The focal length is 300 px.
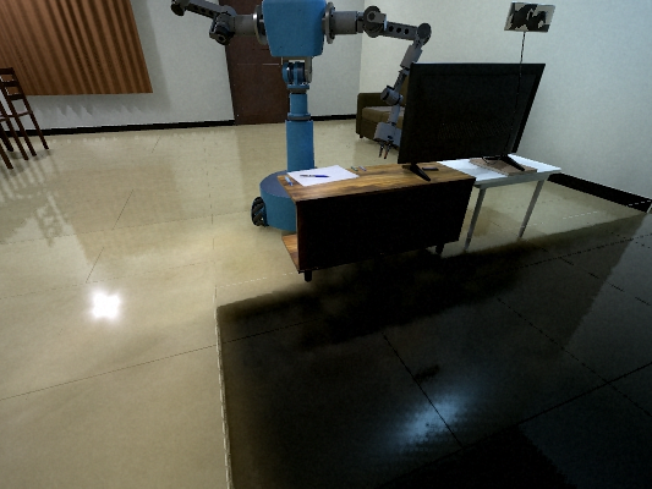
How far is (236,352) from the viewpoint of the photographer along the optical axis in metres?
1.095

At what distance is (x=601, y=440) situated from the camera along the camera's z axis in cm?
86.3

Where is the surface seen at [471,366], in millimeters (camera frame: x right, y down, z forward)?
(510, 429, 1067)

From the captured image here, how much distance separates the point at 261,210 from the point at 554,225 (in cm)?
193.8

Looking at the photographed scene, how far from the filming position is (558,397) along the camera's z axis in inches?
38.26

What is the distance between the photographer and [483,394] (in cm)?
97.6

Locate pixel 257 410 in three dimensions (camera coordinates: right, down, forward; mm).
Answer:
(-211, 509, 913)

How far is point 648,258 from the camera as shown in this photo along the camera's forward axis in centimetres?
169.4

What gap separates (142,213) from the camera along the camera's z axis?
212.0 centimetres

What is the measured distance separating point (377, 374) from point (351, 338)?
0.177 metres

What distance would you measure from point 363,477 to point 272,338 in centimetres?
54.7

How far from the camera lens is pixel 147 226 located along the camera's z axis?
6.373ft

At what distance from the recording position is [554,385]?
1.009 m

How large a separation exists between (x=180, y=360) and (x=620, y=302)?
1.873 metres

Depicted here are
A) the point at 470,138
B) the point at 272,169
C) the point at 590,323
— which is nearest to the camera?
the point at 590,323

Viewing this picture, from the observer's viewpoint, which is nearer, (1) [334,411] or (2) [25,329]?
(1) [334,411]

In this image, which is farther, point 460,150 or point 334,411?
point 460,150
